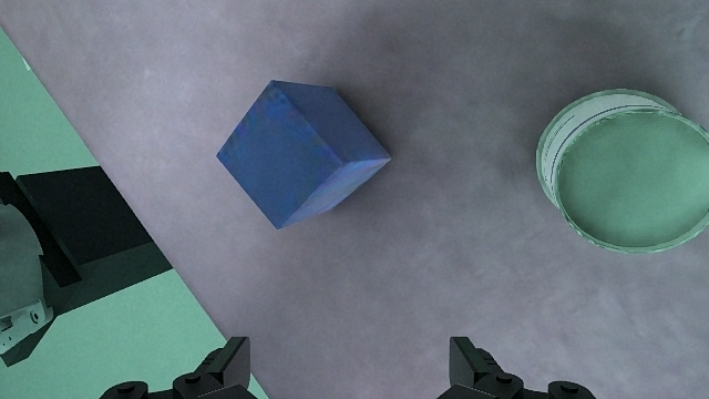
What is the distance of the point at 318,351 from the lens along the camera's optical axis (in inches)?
14.82

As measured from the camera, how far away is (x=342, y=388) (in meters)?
0.372

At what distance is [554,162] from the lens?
17.8cm

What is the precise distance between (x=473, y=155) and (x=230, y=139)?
160 millimetres

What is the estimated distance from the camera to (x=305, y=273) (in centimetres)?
36.7

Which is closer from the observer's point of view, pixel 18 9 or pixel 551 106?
pixel 551 106

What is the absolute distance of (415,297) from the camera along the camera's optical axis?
0.327 m

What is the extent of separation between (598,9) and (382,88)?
0.137m

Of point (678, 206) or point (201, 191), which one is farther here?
point (201, 191)

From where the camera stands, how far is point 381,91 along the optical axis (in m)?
0.308

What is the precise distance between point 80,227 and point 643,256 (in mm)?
588

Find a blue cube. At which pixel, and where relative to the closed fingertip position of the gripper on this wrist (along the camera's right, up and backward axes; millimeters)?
(300, 152), offset (-30, 96, -66)

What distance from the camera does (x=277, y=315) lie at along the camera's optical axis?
389 mm

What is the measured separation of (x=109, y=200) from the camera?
23.40 inches

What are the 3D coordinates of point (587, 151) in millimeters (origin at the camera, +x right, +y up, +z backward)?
(90, 19, -166)

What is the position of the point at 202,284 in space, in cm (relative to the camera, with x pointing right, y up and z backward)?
(-15.0, -8.3, -42.2)

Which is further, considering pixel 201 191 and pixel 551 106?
pixel 201 191

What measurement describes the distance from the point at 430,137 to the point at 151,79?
271 mm
